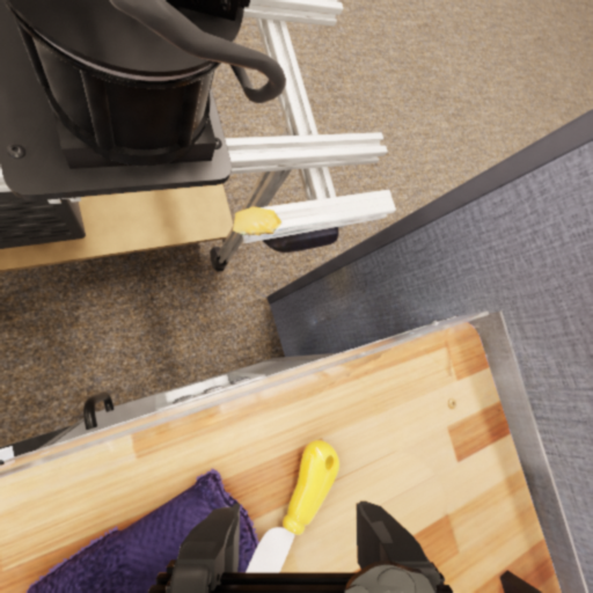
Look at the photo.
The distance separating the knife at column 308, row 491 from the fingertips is 7cm.
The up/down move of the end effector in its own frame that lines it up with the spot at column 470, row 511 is 5cm down.
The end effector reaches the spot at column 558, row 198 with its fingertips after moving 20cm right, 19cm up and 8cm forward.
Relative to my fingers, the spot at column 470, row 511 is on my right.
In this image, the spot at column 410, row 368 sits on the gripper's right.
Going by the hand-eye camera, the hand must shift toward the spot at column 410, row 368 up.
